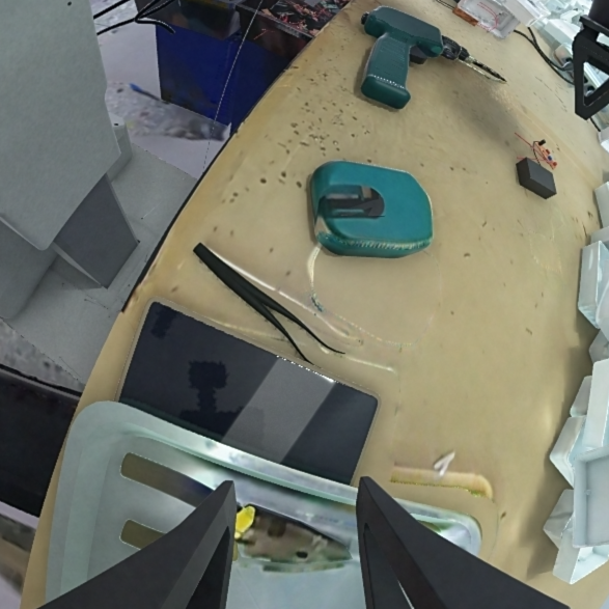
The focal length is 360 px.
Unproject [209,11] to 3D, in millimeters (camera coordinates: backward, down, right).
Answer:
(-642, -714, -222)

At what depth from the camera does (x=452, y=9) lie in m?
0.369

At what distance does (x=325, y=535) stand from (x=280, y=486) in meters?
0.046

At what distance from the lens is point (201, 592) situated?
0.234ft

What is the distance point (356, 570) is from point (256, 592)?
7.3cm

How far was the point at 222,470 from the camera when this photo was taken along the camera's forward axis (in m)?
0.194

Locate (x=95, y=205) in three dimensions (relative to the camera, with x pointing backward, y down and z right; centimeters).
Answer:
(-44.3, -14.8, -29.8)

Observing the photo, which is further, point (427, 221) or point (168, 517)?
point (427, 221)

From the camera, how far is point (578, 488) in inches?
8.99

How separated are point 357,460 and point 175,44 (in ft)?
3.546

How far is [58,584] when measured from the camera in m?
0.130

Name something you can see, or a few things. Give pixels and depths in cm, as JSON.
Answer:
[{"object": "black tweezers", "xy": [256, 303], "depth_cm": 21.8}, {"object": "black box", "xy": [540, 175], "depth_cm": 30.6}]

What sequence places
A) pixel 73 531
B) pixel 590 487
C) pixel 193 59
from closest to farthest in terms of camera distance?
pixel 73 531
pixel 590 487
pixel 193 59

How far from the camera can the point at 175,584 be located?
0.045m

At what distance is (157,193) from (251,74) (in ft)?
1.314

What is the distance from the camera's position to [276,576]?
0.614 feet

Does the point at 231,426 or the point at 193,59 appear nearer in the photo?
the point at 231,426

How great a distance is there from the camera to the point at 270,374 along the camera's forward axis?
0.679ft
